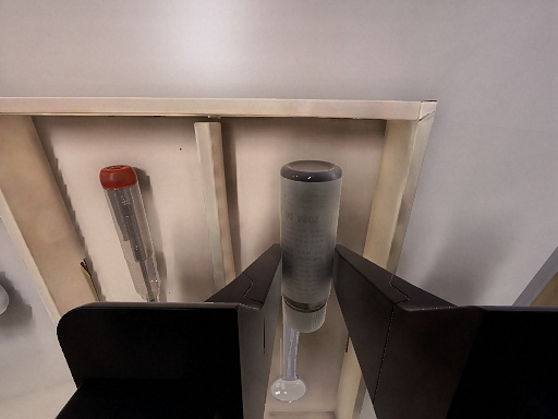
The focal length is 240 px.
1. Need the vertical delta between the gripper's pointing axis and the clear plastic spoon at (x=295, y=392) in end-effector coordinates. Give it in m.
0.146 down
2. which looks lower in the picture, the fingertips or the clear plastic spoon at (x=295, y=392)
the clear plastic spoon at (x=295, y=392)
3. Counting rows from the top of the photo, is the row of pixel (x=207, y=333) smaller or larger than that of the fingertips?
larger
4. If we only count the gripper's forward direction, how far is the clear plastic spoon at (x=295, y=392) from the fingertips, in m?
0.035
